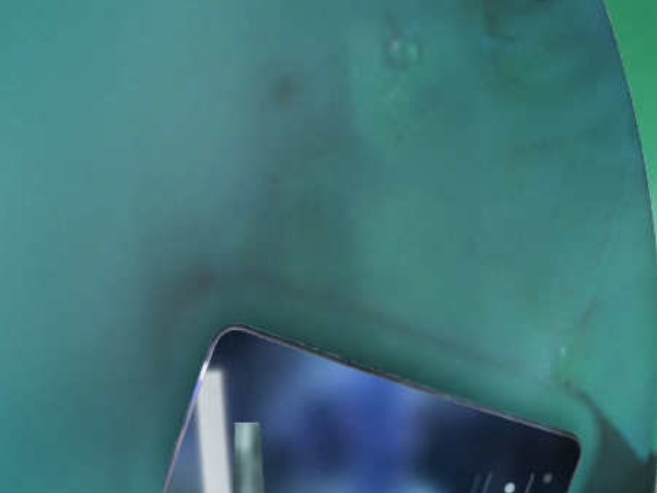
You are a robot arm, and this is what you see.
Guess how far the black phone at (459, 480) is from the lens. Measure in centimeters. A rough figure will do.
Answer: Roughly 18 cm
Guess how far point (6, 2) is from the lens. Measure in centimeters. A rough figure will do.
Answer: Roughly 20 cm
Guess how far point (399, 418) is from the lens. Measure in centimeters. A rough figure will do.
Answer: Roughly 19 cm
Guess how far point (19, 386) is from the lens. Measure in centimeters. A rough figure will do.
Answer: Roughly 18 cm
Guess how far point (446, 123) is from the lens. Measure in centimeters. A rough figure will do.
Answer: Roughly 22 cm
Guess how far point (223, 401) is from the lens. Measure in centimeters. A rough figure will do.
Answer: Roughly 18 cm
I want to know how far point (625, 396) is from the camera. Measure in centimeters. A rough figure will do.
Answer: Roughly 21 cm
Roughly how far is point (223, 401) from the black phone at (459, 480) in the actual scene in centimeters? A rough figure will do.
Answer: Roughly 10 cm
